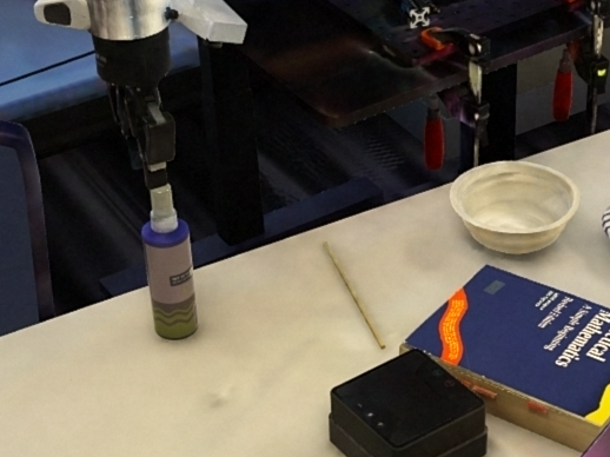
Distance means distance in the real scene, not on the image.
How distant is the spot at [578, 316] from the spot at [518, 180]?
About 0.28 metres
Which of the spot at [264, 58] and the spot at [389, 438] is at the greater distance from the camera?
The spot at [264, 58]
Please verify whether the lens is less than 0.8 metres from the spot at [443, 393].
Nope
